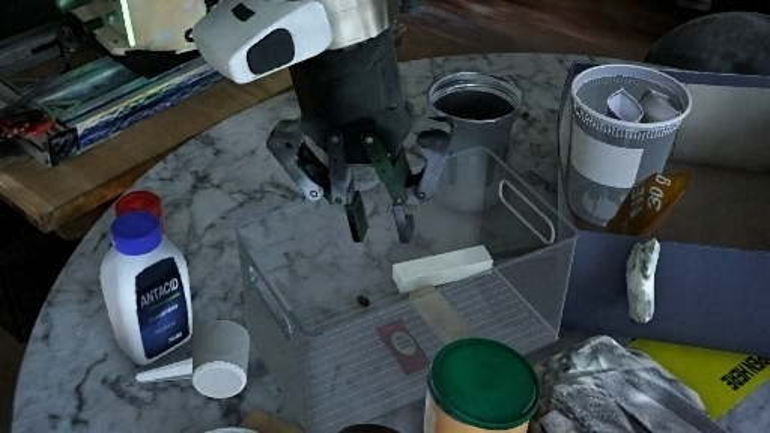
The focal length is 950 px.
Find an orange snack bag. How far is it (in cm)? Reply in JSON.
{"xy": [644, 196], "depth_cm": 88.1}
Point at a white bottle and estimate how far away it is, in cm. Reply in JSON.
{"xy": [163, 317], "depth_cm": 80.9}
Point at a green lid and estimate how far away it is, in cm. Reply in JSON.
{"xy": [474, 373], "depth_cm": 73.7}
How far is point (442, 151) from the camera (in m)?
0.643
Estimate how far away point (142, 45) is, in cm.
119.7
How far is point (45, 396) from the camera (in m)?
0.799
